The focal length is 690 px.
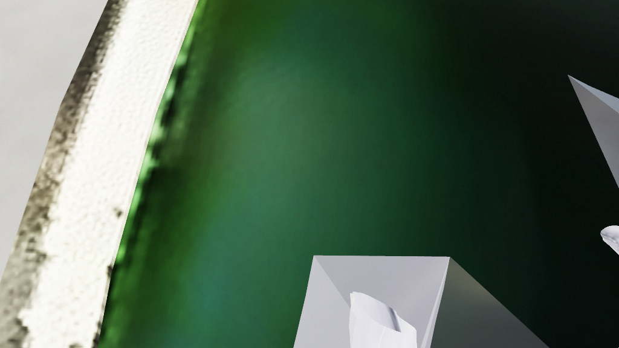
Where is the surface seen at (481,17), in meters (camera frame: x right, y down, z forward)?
(0.103, -0.094, 0.416)

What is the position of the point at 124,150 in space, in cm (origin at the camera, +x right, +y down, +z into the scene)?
(-10.3, -1.3, 38.4)

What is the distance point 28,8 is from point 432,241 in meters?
1.434

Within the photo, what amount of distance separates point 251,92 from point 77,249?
0.428 feet

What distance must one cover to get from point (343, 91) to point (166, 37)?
0.117 metres

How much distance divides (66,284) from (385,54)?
0.217 meters

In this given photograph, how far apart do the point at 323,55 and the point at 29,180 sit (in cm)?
103.5

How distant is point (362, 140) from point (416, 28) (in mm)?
86

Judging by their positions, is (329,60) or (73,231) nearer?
(73,231)

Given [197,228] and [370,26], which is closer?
[197,228]

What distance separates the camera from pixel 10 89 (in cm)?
141.9

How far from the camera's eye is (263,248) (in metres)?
0.351

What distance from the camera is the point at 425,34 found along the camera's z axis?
0.413m

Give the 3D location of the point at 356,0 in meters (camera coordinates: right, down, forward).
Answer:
(0.030, -0.108, 0.433)

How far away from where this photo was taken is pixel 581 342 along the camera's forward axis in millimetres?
312

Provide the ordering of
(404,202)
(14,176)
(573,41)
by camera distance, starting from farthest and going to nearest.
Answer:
(14,176)
(573,41)
(404,202)

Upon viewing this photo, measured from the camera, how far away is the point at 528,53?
399mm

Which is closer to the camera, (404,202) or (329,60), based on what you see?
(404,202)

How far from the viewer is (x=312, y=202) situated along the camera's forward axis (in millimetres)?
362

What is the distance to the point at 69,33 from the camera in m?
1.485

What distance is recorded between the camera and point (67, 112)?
0.402 metres

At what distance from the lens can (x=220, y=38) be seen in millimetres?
427

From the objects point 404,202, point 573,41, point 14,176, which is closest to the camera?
point 404,202
